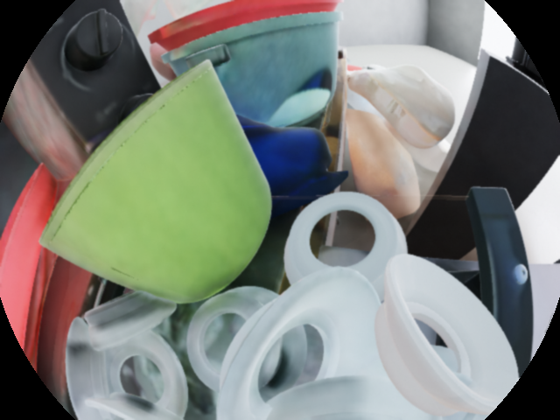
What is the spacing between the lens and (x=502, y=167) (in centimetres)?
14.8

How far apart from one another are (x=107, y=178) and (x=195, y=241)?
3.3 centimetres

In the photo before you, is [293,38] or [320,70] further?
[320,70]

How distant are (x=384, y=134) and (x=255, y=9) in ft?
1.88

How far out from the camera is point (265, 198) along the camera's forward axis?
0.09m

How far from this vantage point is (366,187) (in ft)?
1.47

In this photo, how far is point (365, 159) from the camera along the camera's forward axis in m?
0.47

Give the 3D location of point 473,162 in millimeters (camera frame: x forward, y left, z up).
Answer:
(187, -275, 68)

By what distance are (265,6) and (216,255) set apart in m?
0.16

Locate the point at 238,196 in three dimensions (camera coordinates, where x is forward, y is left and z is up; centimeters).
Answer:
(6.9, 1.5, 0.5)

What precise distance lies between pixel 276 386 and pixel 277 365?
1.1 centimetres

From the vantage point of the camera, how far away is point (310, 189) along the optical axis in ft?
0.48

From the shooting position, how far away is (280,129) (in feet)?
0.61

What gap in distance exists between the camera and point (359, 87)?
1.126 ft

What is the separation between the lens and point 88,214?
0.03 metres

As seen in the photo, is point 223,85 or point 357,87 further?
point 357,87

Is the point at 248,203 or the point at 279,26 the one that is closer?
the point at 248,203
